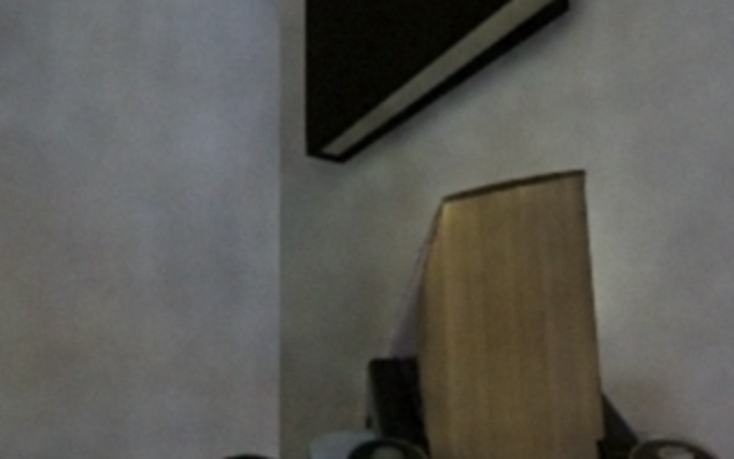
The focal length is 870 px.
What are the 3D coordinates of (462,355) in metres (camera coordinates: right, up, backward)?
(0.015, -0.020, -0.141)

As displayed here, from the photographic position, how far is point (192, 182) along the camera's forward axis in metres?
0.477

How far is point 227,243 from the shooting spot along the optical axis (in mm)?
476

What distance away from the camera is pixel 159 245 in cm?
45.3

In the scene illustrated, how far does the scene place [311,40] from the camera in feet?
1.480

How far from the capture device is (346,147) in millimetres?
435

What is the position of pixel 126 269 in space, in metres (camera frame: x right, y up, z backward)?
(-0.124, -0.020, -0.438)

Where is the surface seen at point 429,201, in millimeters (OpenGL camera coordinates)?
(25, 11, -380)

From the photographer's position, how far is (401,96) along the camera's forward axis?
0.390 metres

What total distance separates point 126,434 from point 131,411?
0.039 ft

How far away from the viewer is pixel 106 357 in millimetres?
416

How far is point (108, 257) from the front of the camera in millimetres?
434

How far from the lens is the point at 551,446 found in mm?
137
